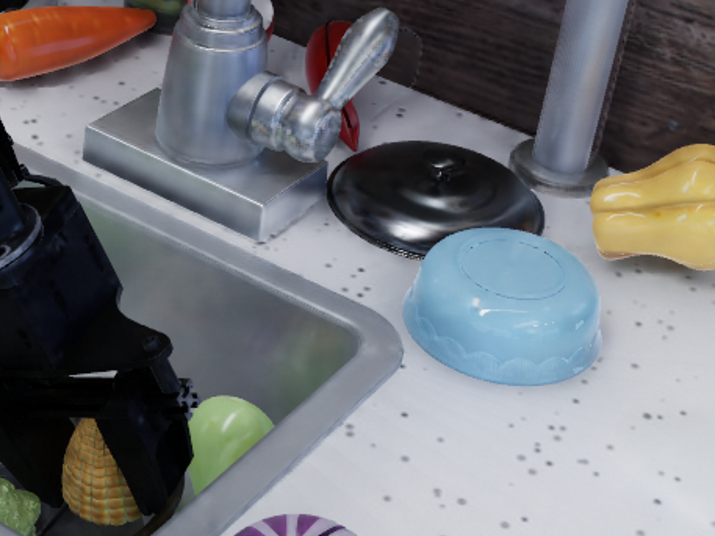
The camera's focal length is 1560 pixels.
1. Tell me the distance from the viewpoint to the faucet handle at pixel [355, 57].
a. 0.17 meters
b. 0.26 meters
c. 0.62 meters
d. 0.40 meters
c.
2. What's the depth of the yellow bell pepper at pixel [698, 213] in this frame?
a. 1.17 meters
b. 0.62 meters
b.
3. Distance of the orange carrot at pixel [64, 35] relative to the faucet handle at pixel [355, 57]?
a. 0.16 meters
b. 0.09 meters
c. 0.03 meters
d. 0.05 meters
a.
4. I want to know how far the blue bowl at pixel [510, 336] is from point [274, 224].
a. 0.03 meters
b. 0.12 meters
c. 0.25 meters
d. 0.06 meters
b.
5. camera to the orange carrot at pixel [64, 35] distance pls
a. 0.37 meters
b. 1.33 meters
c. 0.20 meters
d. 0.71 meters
d.
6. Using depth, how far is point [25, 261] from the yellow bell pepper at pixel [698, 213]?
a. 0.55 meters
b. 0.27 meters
b.
